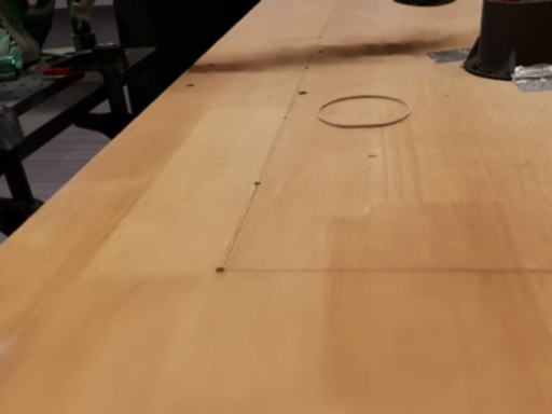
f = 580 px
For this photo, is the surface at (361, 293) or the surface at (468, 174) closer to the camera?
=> the surface at (361, 293)
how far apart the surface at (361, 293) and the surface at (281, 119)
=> 25.6 centimeters
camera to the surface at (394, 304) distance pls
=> 26.7 centimeters
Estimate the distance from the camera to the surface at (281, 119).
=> 50.1 centimeters
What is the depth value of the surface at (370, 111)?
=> 49.9 centimeters
